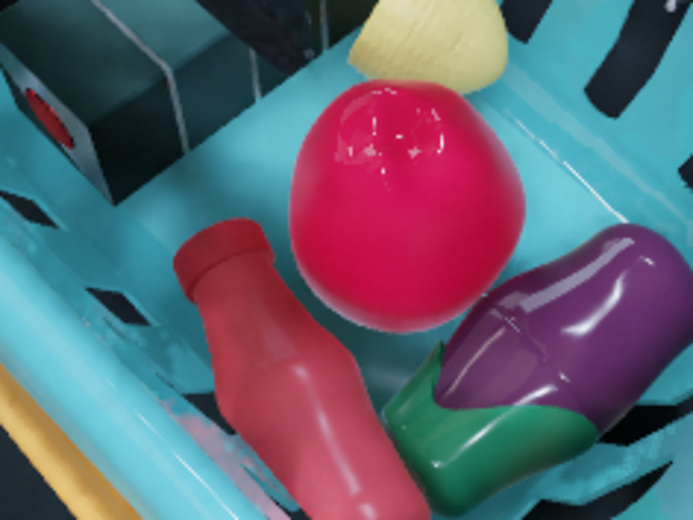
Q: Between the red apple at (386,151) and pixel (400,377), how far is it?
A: 60 millimetres
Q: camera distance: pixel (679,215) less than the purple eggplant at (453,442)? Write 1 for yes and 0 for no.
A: 0
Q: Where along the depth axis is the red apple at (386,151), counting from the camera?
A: 248 millimetres
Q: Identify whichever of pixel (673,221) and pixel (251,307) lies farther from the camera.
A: Pixel (673,221)
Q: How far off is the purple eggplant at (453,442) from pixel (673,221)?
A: 88 millimetres
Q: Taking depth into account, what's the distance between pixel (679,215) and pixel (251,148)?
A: 106 millimetres
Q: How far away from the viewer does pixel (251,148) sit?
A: 309 millimetres
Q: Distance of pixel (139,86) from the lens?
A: 272 millimetres
